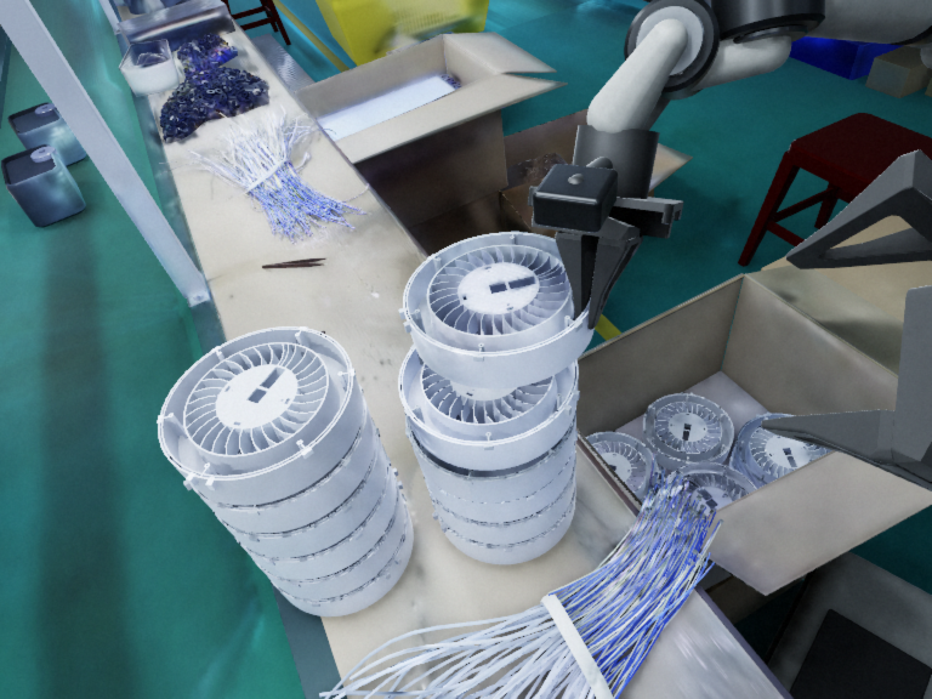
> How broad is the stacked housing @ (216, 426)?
0.16 m.
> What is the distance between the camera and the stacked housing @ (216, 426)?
0.49 m.
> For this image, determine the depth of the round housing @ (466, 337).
0.48 m.
